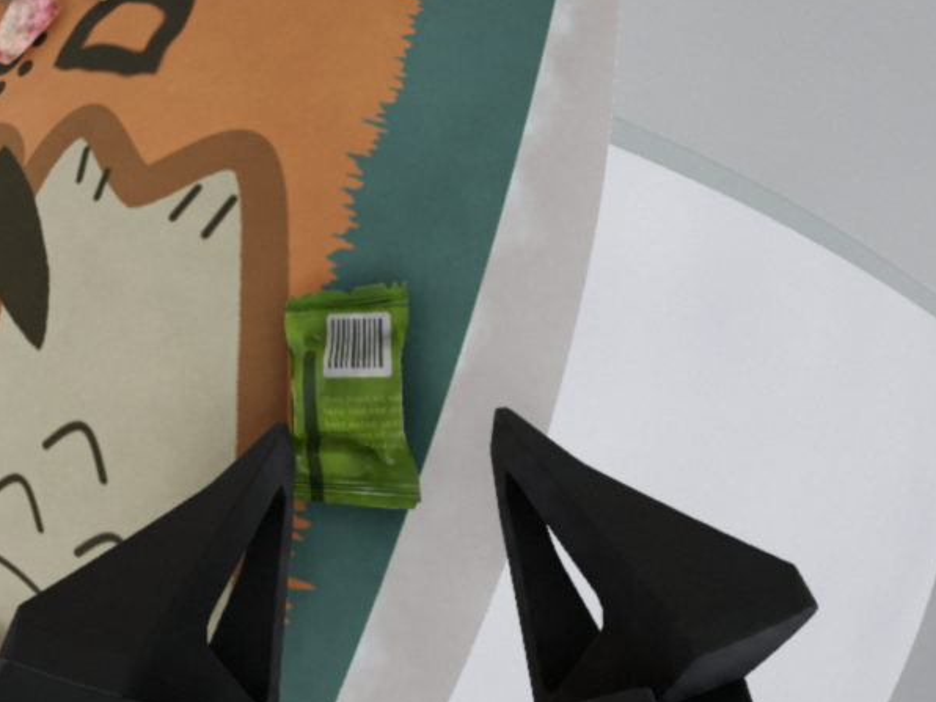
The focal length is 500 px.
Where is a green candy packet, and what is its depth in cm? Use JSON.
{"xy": [358, 429], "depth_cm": 11.5}
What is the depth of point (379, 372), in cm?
11.9
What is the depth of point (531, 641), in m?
0.078
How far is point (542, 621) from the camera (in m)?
0.078
